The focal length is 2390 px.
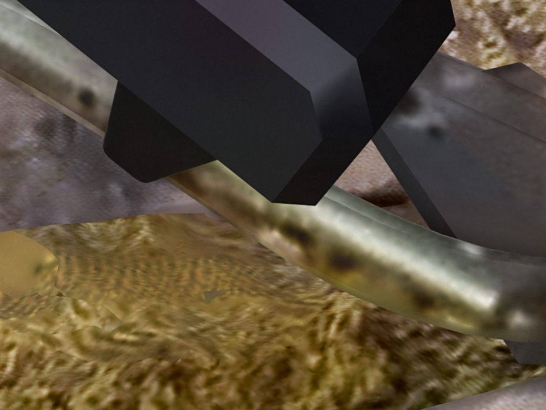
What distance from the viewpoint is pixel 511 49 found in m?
0.956

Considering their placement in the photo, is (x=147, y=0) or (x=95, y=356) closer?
(x=147, y=0)

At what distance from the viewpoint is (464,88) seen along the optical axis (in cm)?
47.7

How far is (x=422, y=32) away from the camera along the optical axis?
364 mm

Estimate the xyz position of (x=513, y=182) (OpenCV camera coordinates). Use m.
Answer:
(0.047, -0.004, 0.464)

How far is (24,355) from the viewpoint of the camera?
773 mm

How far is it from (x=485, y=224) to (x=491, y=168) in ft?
0.047

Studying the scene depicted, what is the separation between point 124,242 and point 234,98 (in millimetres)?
480

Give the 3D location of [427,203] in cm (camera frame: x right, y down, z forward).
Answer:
(3.0, 0.0, 46.1)

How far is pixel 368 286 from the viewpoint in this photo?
440 mm

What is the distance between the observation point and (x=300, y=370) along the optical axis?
761 mm

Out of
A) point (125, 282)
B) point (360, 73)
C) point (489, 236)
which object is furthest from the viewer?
point (125, 282)

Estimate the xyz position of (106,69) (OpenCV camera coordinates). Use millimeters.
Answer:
(-25, -20, 358)

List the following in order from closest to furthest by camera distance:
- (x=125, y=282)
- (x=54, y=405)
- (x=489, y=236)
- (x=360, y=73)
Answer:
1. (x=360, y=73)
2. (x=489, y=236)
3. (x=54, y=405)
4. (x=125, y=282)

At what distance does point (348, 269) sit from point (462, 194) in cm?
3.4

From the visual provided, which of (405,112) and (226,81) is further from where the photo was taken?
(405,112)

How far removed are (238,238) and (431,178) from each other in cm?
38.7

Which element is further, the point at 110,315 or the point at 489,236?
the point at 110,315

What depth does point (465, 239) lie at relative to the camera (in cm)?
45.3

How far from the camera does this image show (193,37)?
0.348 metres

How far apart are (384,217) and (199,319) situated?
0.349 m

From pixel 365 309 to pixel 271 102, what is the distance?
44.1cm

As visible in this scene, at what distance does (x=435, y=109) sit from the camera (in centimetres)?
47.4
